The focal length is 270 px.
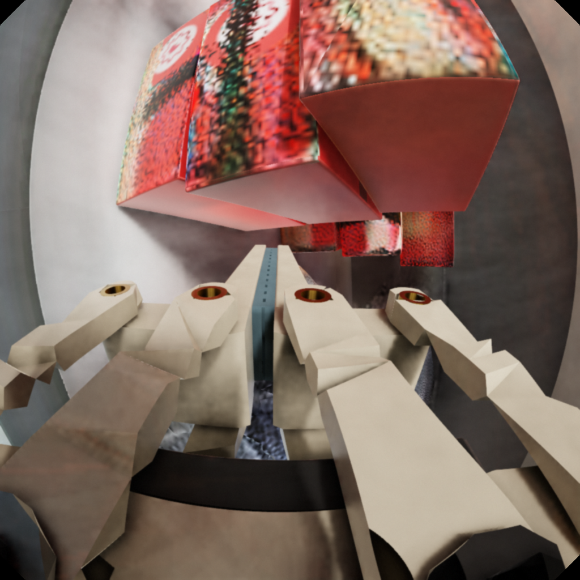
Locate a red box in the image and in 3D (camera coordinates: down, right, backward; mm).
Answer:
(436, 122), at (-47, 41, -58)

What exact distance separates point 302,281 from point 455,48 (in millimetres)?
71

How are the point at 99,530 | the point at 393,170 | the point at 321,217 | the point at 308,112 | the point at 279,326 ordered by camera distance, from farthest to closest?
the point at 321,217, the point at 393,170, the point at 308,112, the point at 279,326, the point at 99,530

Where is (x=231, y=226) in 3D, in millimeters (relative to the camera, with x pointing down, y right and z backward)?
(-48, -44, -200)

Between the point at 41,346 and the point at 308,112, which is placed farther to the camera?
the point at 308,112

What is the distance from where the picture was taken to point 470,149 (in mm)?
68

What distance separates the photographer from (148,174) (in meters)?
0.102

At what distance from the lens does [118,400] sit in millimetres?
19

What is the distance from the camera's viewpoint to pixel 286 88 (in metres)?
0.071

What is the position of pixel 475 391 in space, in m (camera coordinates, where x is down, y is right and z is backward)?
(0.012, 0.022, -0.025)

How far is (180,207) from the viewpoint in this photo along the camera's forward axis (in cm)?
13.4

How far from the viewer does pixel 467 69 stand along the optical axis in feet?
0.120

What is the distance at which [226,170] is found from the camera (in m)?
0.084

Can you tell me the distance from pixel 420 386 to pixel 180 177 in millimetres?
345

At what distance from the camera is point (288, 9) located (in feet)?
0.215

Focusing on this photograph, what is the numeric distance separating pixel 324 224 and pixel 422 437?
9.66 inches

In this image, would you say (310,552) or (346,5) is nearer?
(310,552)

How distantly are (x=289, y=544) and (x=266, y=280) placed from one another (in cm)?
6.0
